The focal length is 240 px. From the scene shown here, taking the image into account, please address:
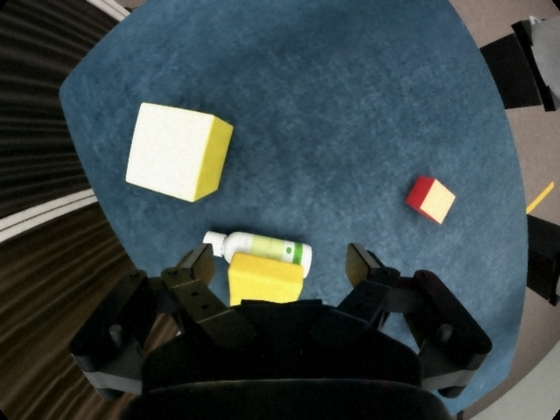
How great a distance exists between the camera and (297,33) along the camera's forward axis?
0.698 feet

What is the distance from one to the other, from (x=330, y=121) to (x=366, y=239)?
0.458 feet

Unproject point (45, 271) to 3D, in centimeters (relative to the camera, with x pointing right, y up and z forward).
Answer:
(-52.4, -13.8, 33.1)

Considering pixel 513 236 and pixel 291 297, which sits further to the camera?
pixel 513 236

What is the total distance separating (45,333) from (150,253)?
0.350 metres

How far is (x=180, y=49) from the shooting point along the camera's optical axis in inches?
8.57

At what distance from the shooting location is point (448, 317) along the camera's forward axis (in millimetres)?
64

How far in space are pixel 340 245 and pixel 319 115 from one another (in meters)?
0.147

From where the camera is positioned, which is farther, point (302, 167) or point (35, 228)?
point (35, 228)

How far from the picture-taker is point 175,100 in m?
0.232

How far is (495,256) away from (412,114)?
274 millimetres

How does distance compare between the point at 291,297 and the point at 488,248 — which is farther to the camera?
the point at 488,248

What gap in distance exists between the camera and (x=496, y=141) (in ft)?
0.748

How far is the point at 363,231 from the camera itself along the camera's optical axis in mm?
261

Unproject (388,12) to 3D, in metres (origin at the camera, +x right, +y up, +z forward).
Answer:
(0.134, 0.244, 0.199)

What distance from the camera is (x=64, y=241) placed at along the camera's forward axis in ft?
1.380

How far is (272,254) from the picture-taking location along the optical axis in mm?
231
